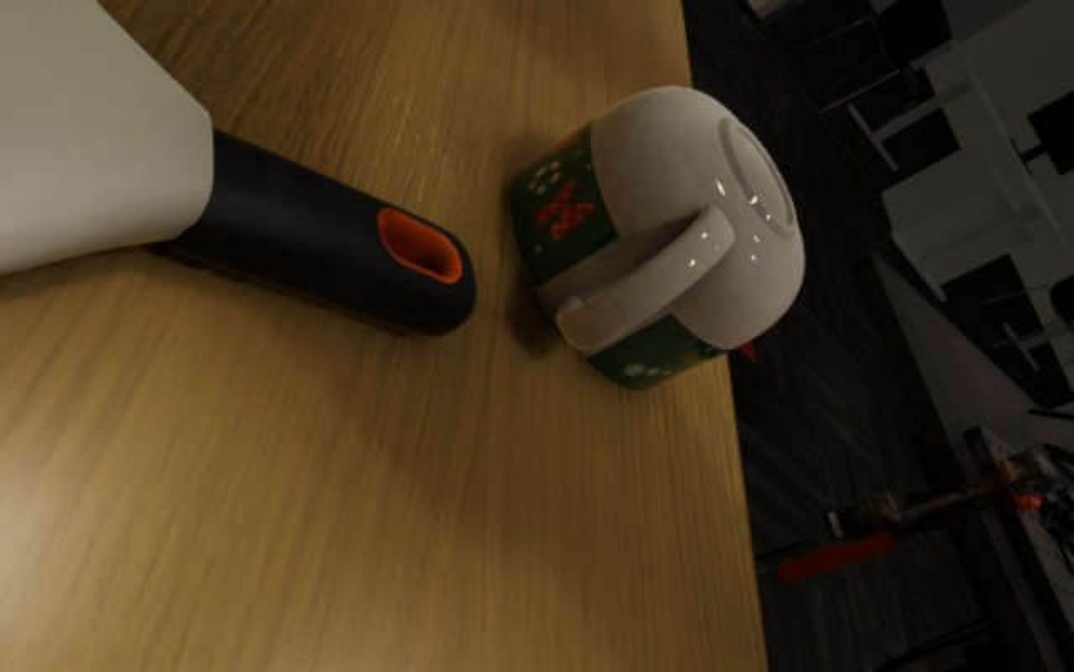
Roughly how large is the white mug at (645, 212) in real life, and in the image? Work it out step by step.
True size ≈ 11.1 cm
Opposite edges: (593, 117), (724, 354)
Apparent size = sqrt((724 - 593)^2 + (354 - 117)^2) = 271 px
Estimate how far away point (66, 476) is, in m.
0.186
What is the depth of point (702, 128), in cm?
34.9
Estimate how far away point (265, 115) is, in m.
0.285
